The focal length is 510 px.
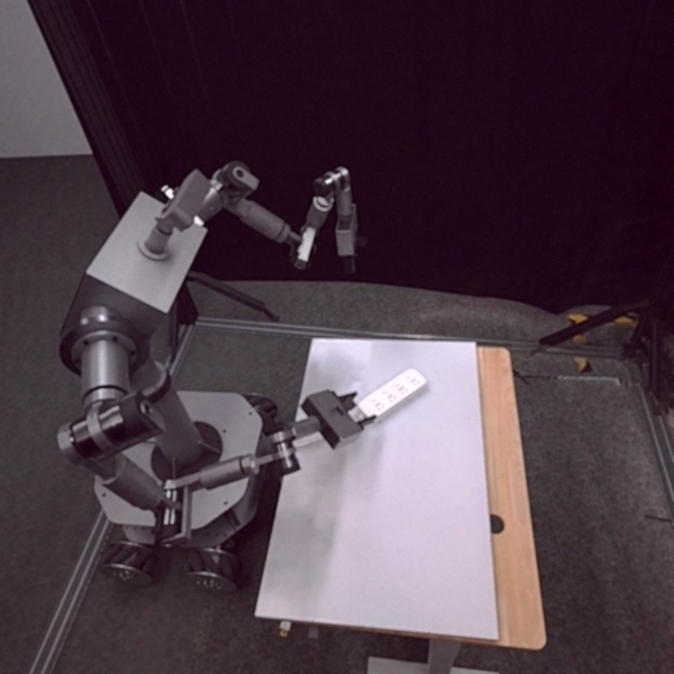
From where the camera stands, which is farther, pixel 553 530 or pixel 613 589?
pixel 553 530

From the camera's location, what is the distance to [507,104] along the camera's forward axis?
2.039m

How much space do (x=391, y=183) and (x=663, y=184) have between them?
1.121 m

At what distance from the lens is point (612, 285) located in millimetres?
2435

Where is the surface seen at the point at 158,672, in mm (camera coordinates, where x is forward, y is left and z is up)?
(1612, 559, -1052)

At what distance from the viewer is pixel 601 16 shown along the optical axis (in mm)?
1736

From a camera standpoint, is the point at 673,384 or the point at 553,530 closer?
the point at 553,530

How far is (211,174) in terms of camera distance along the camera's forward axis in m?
2.517

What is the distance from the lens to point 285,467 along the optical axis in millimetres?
1097

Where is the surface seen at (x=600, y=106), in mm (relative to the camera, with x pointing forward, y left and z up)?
(1918, -984, 859)

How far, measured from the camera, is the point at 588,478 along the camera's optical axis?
74.79 inches

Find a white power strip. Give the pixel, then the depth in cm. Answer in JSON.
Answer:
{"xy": [400, 389], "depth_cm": 142.8}

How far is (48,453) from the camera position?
2.221 m

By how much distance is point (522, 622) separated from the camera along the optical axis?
105.5 cm

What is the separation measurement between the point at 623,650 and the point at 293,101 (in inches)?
91.33

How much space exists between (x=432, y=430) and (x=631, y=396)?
122.0 centimetres

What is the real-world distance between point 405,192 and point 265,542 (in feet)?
5.354

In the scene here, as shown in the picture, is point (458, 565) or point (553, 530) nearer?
point (458, 565)
